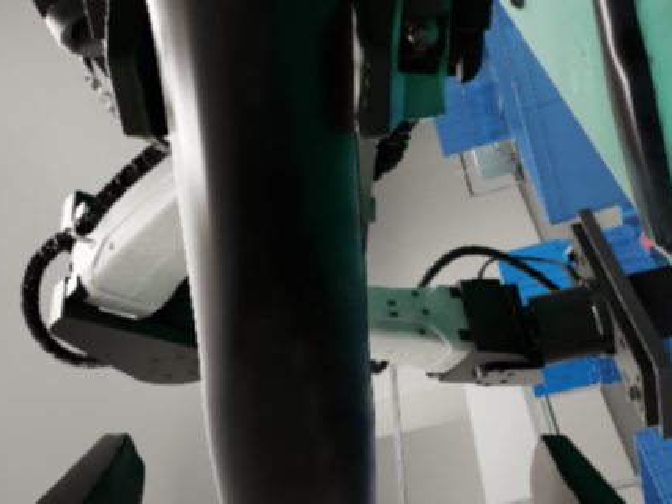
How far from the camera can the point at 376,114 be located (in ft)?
0.34

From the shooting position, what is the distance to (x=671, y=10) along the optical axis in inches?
12.84

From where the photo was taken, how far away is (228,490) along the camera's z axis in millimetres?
152

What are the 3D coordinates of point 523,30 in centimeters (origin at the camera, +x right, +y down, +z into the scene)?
(21.8, -25.8, 79.2)

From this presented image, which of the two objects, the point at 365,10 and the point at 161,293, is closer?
the point at 365,10

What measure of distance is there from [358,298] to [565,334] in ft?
1.56

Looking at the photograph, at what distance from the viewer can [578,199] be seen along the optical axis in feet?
4.38

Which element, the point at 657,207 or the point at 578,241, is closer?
the point at 657,207

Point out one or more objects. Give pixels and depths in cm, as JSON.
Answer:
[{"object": "black handle", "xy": [642, 106], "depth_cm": 38.3}]

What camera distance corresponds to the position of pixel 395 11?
103 mm

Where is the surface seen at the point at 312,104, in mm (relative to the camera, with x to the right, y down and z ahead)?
(-3, -22, 101)

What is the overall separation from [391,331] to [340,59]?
429 millimetres

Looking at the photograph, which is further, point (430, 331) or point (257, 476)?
point (430, 331)

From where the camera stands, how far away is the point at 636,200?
41.8 cm

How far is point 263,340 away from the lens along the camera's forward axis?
0.12m

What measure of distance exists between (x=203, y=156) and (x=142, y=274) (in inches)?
12.07

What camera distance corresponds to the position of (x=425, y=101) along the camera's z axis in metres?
0.15

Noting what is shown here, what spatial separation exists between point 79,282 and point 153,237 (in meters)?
0.06
